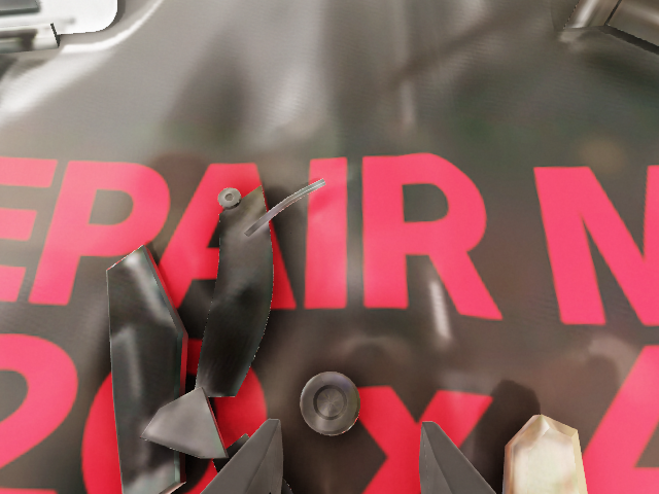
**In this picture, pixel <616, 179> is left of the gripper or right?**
For pixel <616, 179>, it's right.

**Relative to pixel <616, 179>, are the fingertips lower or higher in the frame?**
The fingertips are lower in the frame.

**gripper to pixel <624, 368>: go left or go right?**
Right, that's it.

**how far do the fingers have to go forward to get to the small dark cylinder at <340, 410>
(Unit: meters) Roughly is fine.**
Approx. 0.02 meters.

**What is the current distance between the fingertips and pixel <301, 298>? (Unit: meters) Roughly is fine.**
About 0.05 meters.

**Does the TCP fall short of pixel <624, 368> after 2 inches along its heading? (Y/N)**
N.

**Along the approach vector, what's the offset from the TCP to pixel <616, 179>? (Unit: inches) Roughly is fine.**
Still 3 inches.

